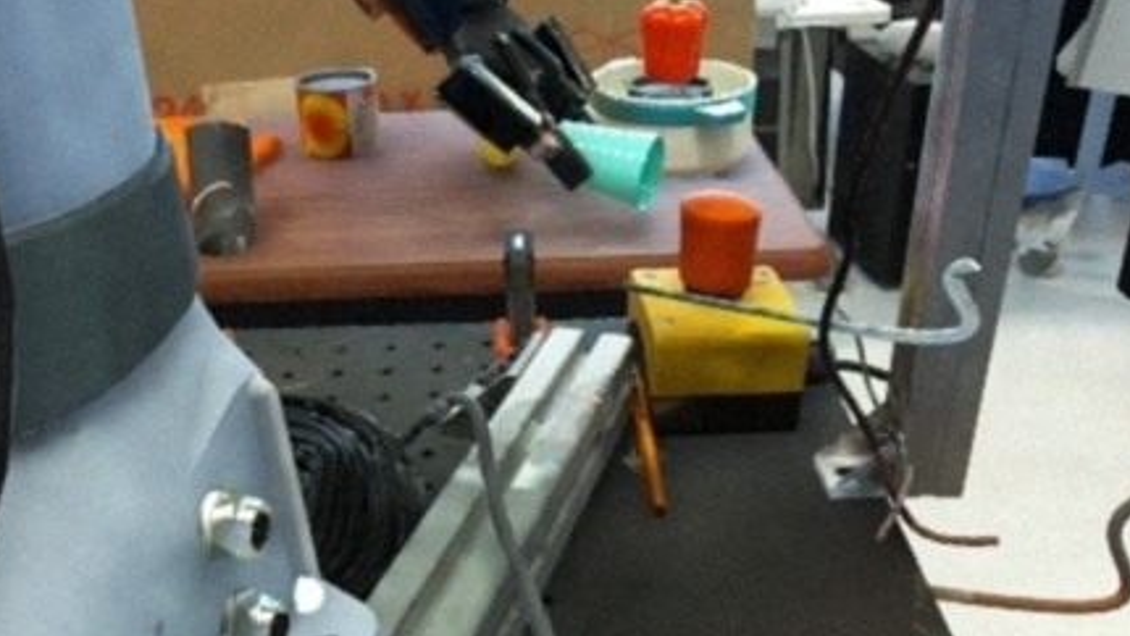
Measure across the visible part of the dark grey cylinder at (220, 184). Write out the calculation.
Actual size ~ 8.9 cm
Edge pixels: (216, 121), (225, 257)
Size in pixels = sqrt((225 - 216)**2 + (257 - 121)**2) = 136 px
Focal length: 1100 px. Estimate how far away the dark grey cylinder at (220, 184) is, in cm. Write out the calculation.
Distance = focal length * actual size / size in pixels = 1100 * 8.9 / 136 = 72.0 cm
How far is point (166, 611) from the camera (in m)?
0.23
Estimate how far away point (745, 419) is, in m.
0.52
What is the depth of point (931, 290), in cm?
42.8
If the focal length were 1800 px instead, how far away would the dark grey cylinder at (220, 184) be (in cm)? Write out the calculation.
Distance = focal length * actual size / size in pixels = 1800 * 8.9 / 136 = 117.8 cm
